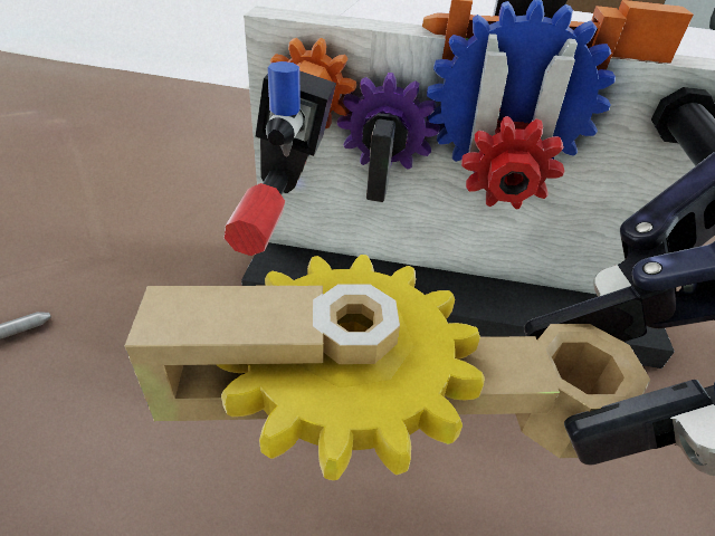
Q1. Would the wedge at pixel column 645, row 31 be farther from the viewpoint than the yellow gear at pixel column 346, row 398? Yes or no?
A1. yes

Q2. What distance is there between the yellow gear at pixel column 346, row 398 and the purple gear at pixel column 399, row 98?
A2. From the yellow gear at pixel column 346, row 398 to the purple gear at pixel column 399, row 98 it is 228 mm.

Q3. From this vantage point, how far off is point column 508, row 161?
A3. Point column 508, row 161 lies at roughly 265 mm from the camera.

